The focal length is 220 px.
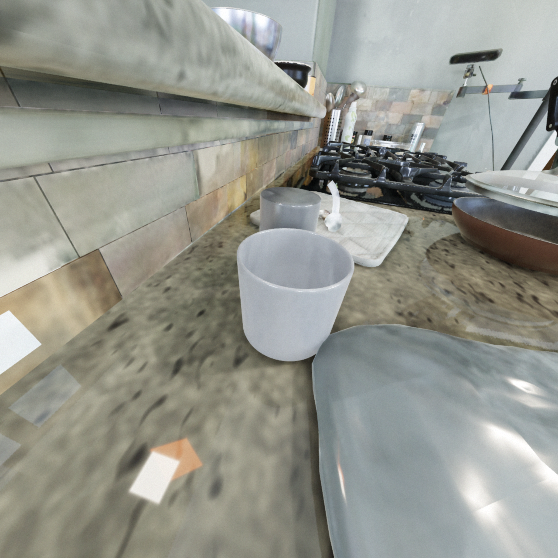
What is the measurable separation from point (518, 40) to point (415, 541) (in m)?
1.74

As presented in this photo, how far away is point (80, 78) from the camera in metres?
0.07

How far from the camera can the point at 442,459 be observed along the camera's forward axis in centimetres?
8.7

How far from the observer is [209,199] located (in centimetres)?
27.6

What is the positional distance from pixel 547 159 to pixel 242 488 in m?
1.88

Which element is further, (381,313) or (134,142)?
(381,313)

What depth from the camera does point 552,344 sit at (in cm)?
17.2

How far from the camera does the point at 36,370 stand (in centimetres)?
12.7

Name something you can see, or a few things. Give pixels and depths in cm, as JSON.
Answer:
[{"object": "white bottle", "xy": [345, 138], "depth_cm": 104.3}, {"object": "gray cup", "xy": [293, 319], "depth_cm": 11.5}, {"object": "stovetop grate", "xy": [402, 168], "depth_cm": 49.9}, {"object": "glass pan lid", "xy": [539, 187], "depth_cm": 23.9}]

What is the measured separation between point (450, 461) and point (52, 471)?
0.17 m

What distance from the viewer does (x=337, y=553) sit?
7.3 cm

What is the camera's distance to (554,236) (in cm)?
33.1

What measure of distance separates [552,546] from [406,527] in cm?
4.7

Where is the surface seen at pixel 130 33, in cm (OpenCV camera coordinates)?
(-4.6, -7.6, 6.7)

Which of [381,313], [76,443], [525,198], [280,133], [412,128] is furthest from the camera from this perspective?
[412,128]

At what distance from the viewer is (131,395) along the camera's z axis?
12.0cm

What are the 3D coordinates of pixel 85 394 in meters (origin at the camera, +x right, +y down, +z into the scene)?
(-0.107, 0.063, 0.119)
